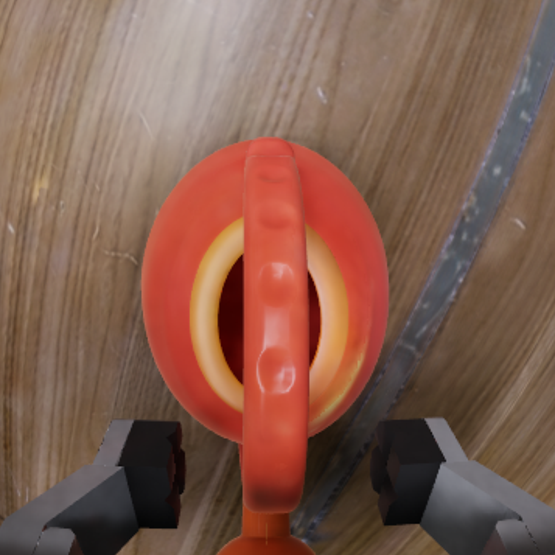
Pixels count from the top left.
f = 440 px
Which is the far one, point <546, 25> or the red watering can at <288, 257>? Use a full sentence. Of point <546, 25> and the red watering can at <288, 257>, the one with the larger depth is point <546, 25>.
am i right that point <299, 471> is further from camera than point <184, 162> No.
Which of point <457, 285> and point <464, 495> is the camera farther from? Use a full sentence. Of point <457, 285> and point <464, 495>, the more remote from the camera is point <457, 285>.
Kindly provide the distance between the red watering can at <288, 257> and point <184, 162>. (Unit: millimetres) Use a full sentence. The 3D distance between the red watering can at <288, 257> and point <184, 162> comes to 137 mm.
